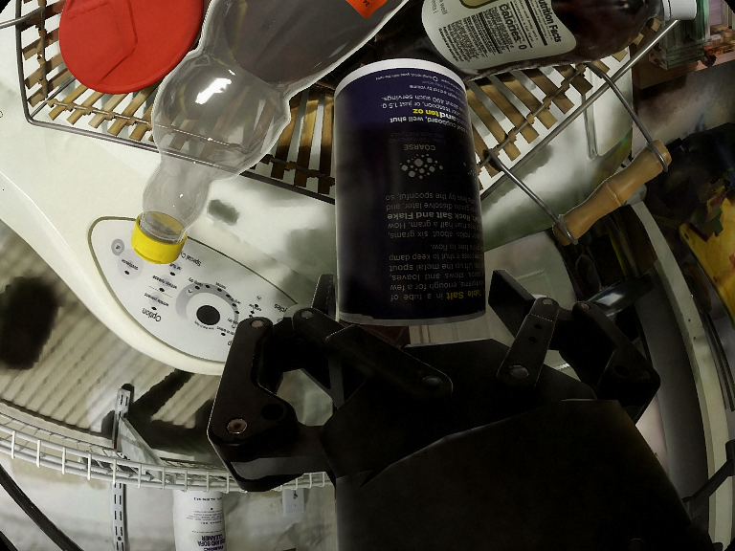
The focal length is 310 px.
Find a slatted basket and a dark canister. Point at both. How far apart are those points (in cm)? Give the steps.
Slatted basket: at (658, 156), depth ~ 12.4 cm
Dark canister: at (391, 254), depth ~ 13.8 cm
Difference in the image plane ~ 18.4 cm
Depth difference = 13.8 - 12.4 = 1.4 cm
Distance = sqrt(difference in the image plane**2 + depth difference**2) = sqrt(18.4**2 + 1.4**2) = 18.5 cm
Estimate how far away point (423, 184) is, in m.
0.136
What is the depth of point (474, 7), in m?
0.105
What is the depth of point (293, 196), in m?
0.328
